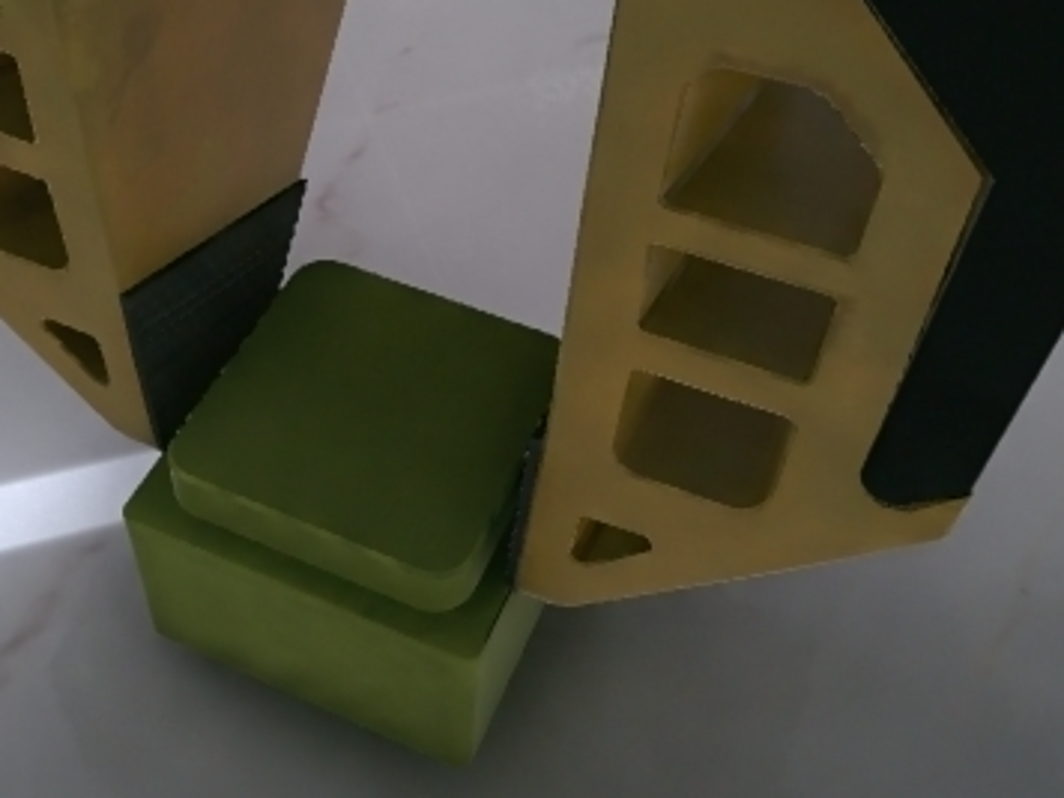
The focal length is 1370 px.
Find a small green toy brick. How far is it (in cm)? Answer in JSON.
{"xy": [339, 488], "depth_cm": 10.7}
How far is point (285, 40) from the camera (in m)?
0.116
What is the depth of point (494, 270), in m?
0.157
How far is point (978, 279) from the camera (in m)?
0.069
